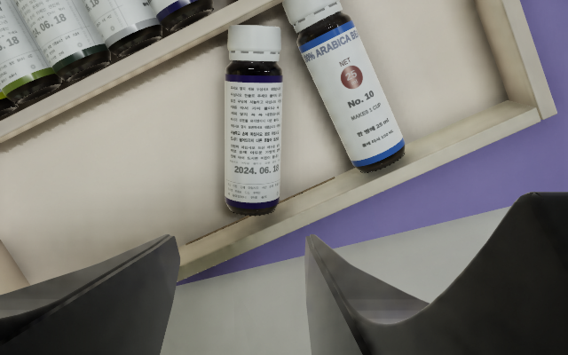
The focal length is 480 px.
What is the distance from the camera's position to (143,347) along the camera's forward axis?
10.6cm

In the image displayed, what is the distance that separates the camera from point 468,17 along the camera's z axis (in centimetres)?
20.4

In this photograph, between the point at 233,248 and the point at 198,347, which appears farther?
the point at 198,347

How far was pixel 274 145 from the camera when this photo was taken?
0.661 feet

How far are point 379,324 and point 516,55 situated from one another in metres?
0.172

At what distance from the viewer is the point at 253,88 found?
19.1 cm

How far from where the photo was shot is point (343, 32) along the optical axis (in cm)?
18.7

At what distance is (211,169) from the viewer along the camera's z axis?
0.225 meters

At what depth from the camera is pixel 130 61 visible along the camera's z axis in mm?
190

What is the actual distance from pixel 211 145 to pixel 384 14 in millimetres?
95

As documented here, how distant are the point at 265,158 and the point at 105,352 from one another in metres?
0.123

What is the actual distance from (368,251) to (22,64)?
17.3 cm

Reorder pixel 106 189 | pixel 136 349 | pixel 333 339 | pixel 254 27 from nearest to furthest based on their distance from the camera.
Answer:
pixel 333 339
pixel 136 349
pixel 254 27
pixel 106 189

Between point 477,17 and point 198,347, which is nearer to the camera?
point 477,17

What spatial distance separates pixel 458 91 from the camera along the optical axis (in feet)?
0.700

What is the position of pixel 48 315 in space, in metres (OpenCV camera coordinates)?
(-0.032, 0.019, 0.065)

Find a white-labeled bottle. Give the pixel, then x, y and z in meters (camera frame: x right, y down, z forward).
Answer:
(252, 177), at (-0.013, 0.000, 0.200)

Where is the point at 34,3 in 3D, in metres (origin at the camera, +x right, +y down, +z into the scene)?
(-0.096, -0.066, 0.185)
